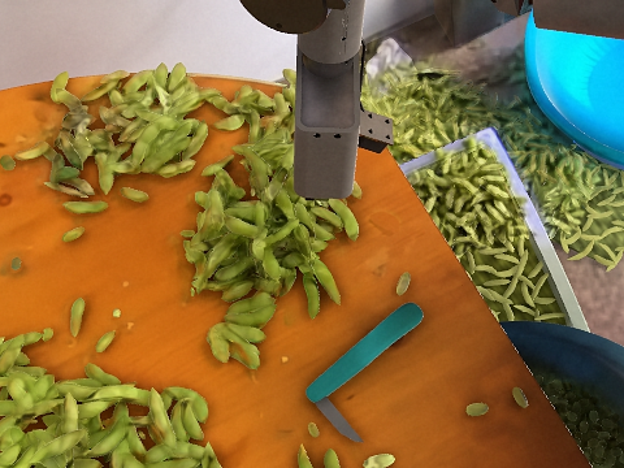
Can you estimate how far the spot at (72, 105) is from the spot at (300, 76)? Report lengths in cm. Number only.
34.8
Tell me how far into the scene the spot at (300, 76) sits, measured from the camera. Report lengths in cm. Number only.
69.1
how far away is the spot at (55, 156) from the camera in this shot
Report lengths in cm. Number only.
92.7
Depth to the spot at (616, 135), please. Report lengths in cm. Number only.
164.8
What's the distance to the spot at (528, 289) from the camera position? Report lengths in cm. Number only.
144.0
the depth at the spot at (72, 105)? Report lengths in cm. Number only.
95.0
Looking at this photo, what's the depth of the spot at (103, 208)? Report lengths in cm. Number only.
89.3
